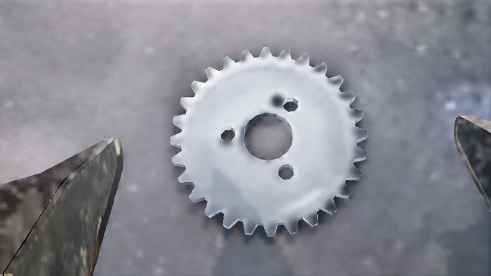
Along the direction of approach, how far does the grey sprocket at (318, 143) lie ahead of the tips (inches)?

1.5 inches

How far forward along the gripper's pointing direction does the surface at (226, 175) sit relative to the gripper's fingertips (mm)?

31 millimetres

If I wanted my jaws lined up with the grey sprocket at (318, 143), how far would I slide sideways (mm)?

13 millimetres to the right

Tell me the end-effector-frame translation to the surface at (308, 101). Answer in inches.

0.4 inches to the right, then 0.4 inches down, then 1.8 inches forward

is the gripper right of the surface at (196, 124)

Yep

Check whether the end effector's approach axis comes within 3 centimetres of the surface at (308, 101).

Yep

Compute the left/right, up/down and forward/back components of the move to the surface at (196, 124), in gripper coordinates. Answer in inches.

1.0 inches to the left, then 0.7 inches down, then 1.7 inches forward

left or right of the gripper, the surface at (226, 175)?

Left

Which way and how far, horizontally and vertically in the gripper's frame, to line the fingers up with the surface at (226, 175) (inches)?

0.6 inches to the left, then 1.1 inches down

